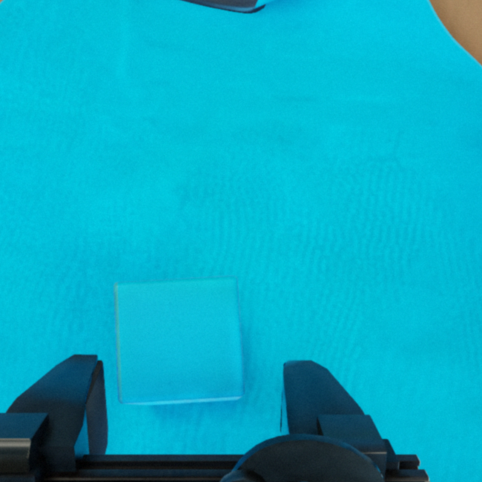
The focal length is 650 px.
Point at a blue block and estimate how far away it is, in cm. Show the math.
Position in the image: (160, 339)
Edges: (115, 344), (241, 337)
Apparent size = √((241 − 115)² + (344 − 337)²) = 126 px
Real size ≈ 3.0 cm
Distance = focal length × real size ÷ apparent size = 650 × 3.0 ÷ 126 = 15.5 cm
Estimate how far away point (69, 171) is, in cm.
22.0
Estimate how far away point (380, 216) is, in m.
0.22
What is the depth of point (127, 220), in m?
0.21
